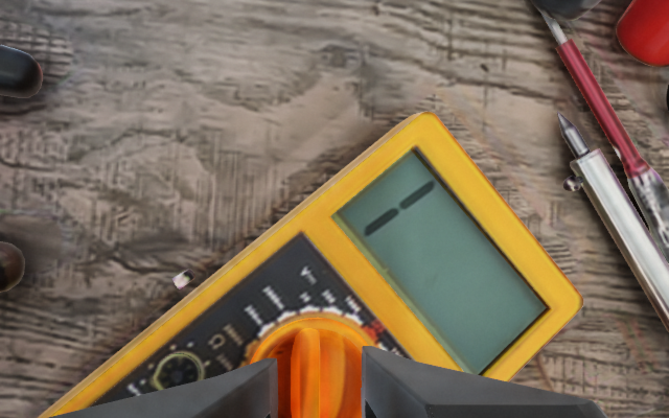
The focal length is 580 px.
1. In order to align with the soldering iron at (x=632, y=229), should the arm translate left or right? Reply in plain English.
Relative to the gripper, the soldering iron at (x=632, y=229) is on the right.
2. In order to align with the spot at pixel (x=648, y=316), should the arm translate left or right? Reply in plain English.
Relative to the gripper, the spot at pixel (x=648, y=316) is on the right.
3. In order to align with the test screwdriver at (x=658, y=218), should the arm translate left or right? Reply in plain English.
Relative to the gripper, the test screwdriver at (x=658, y=218) is on the right.
4. In order to align with the spot at pixel (x=154, y=48), should the arm translate left or right? Reply in plain English.
Relative to the gripper, the spot at pixel (x=154, y=48) is on the left.
5. Lining up with the spot at pixel (x=291, y=24) — what's the left/right and up/down move for the gripper? Reply in plain English.
Aligning the claw with the spot at pixel (x=291, y=24) in the end effector's frame takes 1 cm to the left and 8 cm up.
6. From the camera, how far is the test screwdriver at (x=658, y=218)? Reply in plain English.
The test screwdriver at (x=658, y=218) sits 18 cm from the camera.
